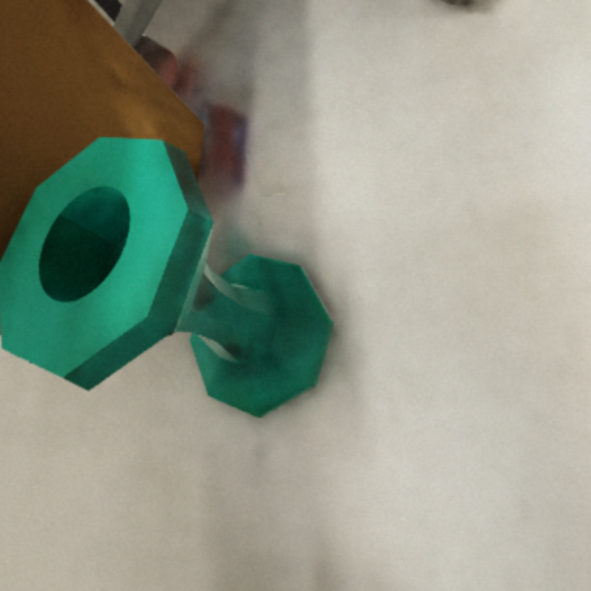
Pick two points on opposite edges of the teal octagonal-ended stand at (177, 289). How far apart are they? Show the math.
Physical size ≈ 23.4 cm
Opposite edges: (22, 216), (324, 360)
Size in pixels = √((324 − 22)² + (360 − 216)²) = 335 px
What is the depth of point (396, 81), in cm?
44.5
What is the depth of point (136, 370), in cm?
43.2
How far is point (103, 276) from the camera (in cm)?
28.1
